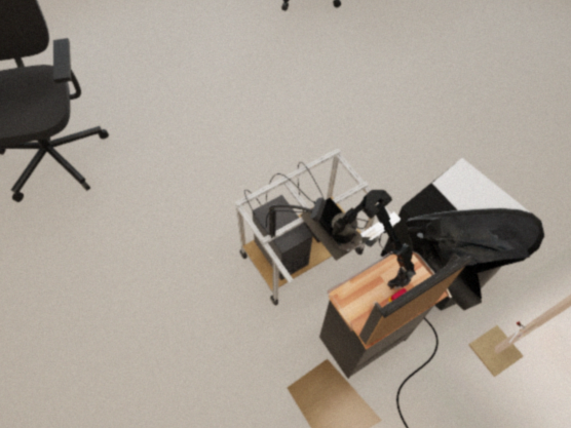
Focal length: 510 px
how far is it the spot at (327, 322) to the spot at (461, 187)
(Unit: m) A rough figure will do. Tell me briefly. Answer: roughly 0.9 metres
what is distance of the spot at (512, 210) to the camera
(Unit: m) A rough figure will do. Tell me briefly. Answer: Estimated at 2.2 metres.
I want to know how far the spot at (255, 230) is from the spot at (26, 110). (Unit: m) A rough figure will do. Tell me briefly. Answer: Roughly 1.3 metres.
what depth is the spot at (26, 110) at
(Unit: m) A rough figure will do. Tell me briefly. Answer: The camera is 2.5 metres from the spot at (26, 110).
Does the spot at (327, 322) fall at a range of less than 1 metre from the camera? Answer: No.
